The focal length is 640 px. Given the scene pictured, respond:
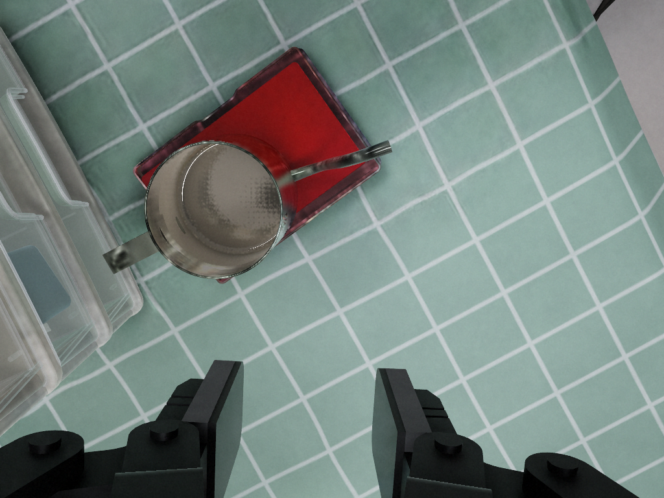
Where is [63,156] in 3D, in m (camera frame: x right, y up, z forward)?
(-0.157, 0.054, 0.372)

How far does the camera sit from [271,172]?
29.3 cm

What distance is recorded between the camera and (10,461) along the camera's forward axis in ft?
0.33

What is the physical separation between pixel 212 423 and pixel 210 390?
0.051ft

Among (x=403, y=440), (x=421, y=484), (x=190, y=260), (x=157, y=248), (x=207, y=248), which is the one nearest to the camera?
(x=421, y=484)

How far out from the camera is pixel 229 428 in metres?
0.14

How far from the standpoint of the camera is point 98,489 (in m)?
0.10

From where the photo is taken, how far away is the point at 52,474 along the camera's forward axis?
0.10 meters

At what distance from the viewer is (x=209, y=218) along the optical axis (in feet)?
1.22

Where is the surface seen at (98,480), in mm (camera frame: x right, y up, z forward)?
(-39, -38, 105)

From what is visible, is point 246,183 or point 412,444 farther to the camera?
point 246,183

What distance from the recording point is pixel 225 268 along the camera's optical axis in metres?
0.33

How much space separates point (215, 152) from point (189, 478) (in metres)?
0.29

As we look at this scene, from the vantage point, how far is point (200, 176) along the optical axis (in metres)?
0.37

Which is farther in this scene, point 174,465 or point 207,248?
point 207,248

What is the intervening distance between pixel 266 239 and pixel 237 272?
0.08 meters

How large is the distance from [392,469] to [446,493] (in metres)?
0.04

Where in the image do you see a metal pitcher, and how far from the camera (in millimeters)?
[221,218], 373 millimeters
